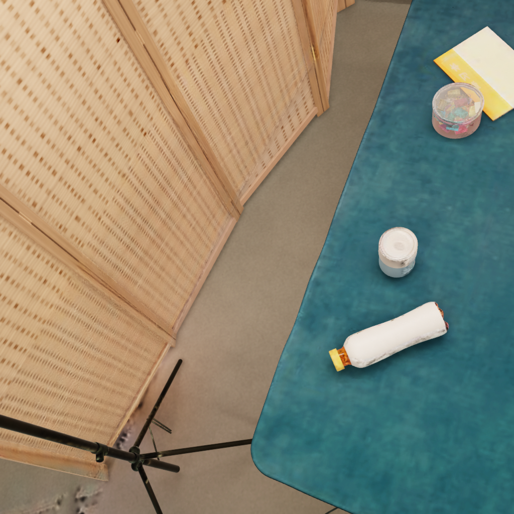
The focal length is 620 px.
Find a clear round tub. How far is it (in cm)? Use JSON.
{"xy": [443, 130], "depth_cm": 130.8}
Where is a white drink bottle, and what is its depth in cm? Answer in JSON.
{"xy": [365, 351], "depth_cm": 111.7}
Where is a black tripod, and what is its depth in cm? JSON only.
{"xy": [136, 457], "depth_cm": 157.0}
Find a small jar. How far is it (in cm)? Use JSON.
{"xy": [392, 272], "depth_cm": 120.3}
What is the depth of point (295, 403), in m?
1.171
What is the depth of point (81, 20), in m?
1.257
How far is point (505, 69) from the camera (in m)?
1.352
